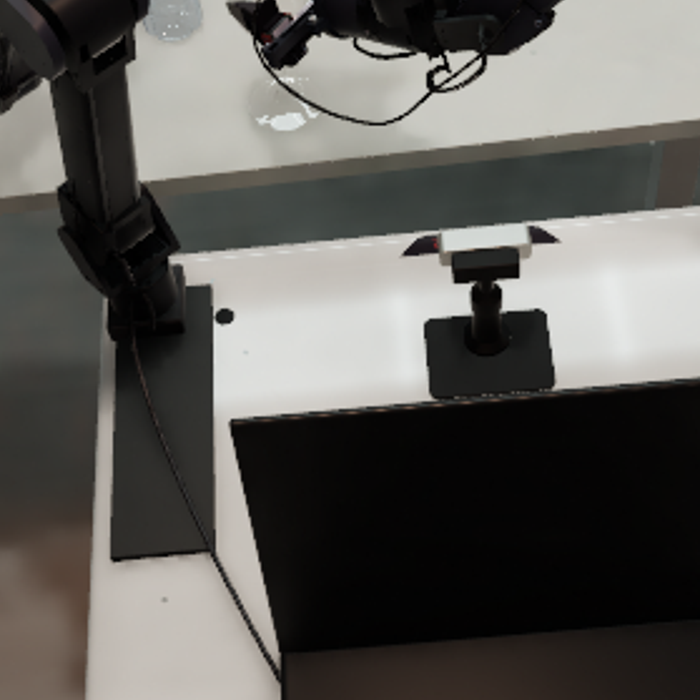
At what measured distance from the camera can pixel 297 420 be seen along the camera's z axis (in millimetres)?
947

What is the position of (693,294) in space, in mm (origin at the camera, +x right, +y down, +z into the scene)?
(306, -48, 1296)

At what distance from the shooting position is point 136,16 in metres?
1.032

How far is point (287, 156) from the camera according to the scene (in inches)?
56.43

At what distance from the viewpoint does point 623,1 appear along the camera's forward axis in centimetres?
151.6

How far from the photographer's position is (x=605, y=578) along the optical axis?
1060 millimetres

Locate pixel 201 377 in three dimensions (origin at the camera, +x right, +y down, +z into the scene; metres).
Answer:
(-0.130, 0.025, 1.283)

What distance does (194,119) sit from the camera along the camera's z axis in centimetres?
147.2

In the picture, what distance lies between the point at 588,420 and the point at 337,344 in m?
0.388

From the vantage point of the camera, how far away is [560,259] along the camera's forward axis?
133.2cm

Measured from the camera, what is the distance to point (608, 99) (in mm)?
1441

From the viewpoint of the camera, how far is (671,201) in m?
1.925

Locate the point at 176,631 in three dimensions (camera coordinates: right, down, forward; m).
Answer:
(-0.139, 0.226, 1.152)

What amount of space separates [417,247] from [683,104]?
0.306 m
